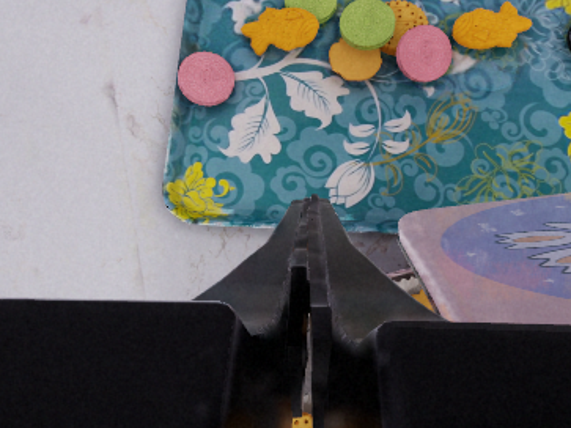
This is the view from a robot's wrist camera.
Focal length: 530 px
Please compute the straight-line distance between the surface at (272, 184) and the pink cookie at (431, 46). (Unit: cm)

16.7 cm

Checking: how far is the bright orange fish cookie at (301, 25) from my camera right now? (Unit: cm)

41.9 cm

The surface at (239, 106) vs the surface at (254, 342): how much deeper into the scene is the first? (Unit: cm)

37.8 cm

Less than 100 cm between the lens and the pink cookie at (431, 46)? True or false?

True

